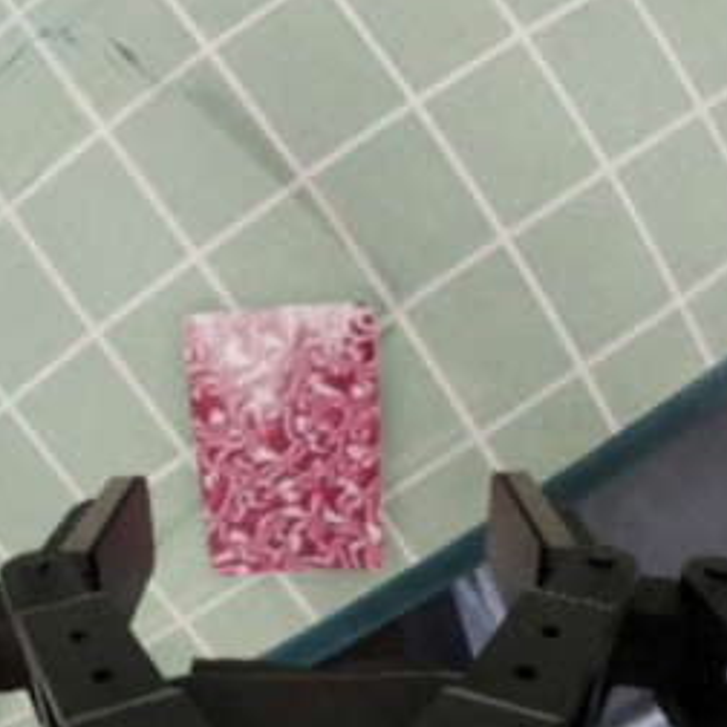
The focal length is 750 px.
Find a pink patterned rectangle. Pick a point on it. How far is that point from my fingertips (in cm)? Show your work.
Where the fingertips would meet: at (319, 515), depth ≈ 15.6 cm
Pink patterned rectangle: at (318, 465), depth ≈ 22.8 cm
Ahead = object depth - fingertip depth = 22.8 - 15.6 = 7.2 cm
Right of the fingertips ≈ 0.0 cm
Down from the fingertips ≈ -0.7 cm
Distance = √(ahead² + right² + down²) = √(7.2² + 0.0² + (-0.7)²) = 7.2 cm
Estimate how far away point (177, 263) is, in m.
0.21
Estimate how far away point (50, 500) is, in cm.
23.5
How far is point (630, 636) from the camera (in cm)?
10.4
